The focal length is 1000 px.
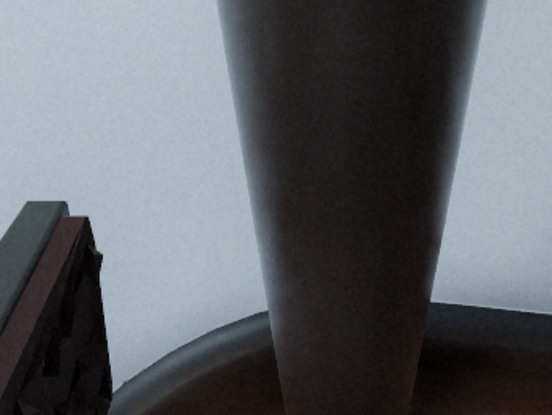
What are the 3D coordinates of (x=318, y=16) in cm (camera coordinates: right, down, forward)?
(0.2, -0.9, 4.6)

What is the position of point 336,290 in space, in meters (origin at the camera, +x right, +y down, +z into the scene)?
(0.004, 0.006, 0.073)

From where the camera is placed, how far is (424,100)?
0.053 m

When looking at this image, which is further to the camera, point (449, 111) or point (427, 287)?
point (427, 287)

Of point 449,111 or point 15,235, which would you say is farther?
point 15,235

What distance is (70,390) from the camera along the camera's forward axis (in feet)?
0.259

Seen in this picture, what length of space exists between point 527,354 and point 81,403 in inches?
2.51

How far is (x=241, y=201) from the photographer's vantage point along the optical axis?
0.509 feet

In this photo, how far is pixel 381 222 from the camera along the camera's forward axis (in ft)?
0.209

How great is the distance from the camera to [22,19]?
0.562 feet

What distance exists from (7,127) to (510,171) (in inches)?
3.18

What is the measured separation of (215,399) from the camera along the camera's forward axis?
128 millimetres

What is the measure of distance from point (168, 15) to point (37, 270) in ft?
0.325

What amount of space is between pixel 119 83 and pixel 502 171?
0.209 feet

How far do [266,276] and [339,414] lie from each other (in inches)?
0.98

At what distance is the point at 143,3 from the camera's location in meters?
0.170

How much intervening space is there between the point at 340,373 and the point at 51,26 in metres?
0.103

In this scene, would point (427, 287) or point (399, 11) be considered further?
point (427, 287)

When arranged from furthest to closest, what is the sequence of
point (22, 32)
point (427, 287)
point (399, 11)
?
point (22, 32), point (427, 287), point (399, 11)

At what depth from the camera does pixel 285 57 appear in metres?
0.050

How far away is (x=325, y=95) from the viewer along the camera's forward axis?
5.1cm

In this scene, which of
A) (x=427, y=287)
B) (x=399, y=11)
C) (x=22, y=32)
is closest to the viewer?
(x=399, y=11)

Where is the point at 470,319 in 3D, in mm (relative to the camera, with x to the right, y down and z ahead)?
(25, 14, 125)
